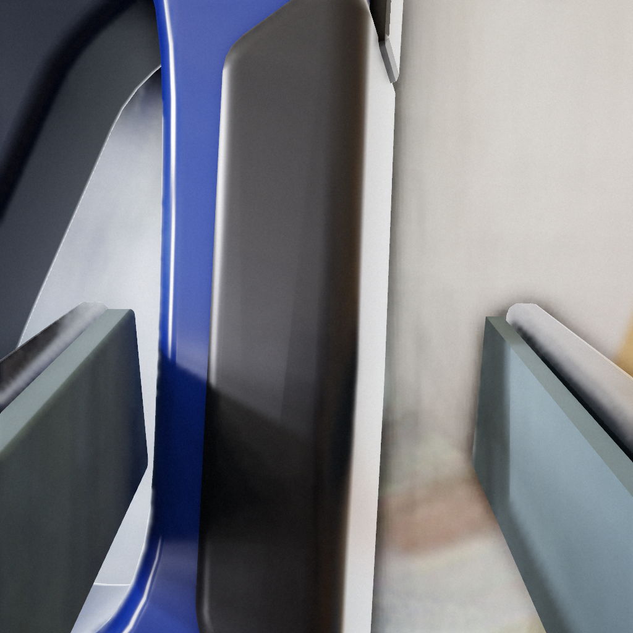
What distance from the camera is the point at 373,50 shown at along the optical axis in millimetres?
66

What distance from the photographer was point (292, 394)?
6.2 centimetres

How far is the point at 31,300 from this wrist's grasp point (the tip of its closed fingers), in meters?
0.045

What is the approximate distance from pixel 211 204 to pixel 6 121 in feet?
0.106

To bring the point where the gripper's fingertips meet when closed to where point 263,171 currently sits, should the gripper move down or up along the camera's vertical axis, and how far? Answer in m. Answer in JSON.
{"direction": "up", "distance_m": 0.024}

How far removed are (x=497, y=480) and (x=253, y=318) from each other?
0.033 meters

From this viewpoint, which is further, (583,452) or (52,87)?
(52,87)

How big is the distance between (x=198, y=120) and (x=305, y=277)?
0.067ft

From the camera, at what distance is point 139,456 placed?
77 millimetres

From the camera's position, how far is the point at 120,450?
6.9 cm

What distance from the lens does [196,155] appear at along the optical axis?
0.065 meters

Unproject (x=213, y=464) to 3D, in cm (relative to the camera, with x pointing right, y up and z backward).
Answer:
(-1.1, -1.5, -6.4)

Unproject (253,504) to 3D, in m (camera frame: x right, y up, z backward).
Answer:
(-0.006, -0.019, -0.063)

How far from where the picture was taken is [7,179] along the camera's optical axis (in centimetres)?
7.8

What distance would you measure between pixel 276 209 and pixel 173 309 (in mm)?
15

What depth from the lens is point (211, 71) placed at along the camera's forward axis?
6.5 centimetres

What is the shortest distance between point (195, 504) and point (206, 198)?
0.032 metres

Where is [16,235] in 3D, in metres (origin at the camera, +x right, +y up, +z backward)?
(-0.040, 0.011, -0.083)

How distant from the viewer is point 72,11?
0.075m

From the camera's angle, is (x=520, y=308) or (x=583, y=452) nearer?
(x=583, y=452)

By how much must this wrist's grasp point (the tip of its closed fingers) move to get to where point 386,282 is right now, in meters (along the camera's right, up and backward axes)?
(0.010, 0.014, -0.005)

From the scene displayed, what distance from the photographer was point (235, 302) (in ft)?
0.208

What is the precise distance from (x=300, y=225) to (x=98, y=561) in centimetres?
3.9

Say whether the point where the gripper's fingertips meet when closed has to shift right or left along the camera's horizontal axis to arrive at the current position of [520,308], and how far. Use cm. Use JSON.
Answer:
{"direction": "right", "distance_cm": 2.5}

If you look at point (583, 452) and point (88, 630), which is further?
point (88, 630)
